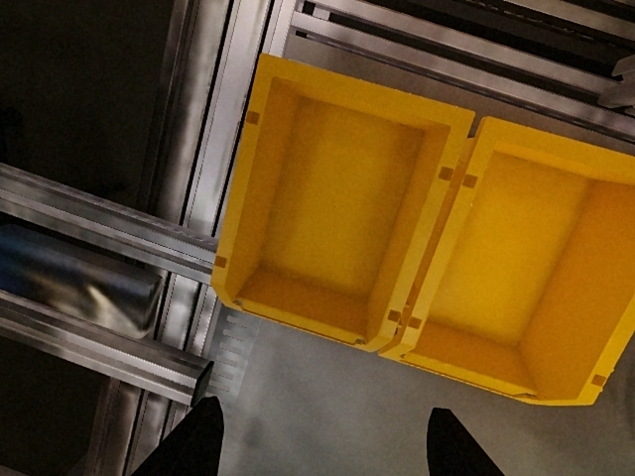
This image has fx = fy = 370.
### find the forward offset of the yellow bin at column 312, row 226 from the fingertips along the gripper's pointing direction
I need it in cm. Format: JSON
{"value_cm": 20.4}

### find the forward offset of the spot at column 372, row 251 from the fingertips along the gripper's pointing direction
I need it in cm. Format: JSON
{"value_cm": 19.5}

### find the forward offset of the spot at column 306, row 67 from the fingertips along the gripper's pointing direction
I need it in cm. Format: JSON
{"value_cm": 15.8}

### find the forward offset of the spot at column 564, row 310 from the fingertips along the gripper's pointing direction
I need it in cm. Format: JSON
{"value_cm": 14.7}

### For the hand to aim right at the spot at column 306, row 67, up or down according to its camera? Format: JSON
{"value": "up"}

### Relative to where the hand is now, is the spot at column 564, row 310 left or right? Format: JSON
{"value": "right"}

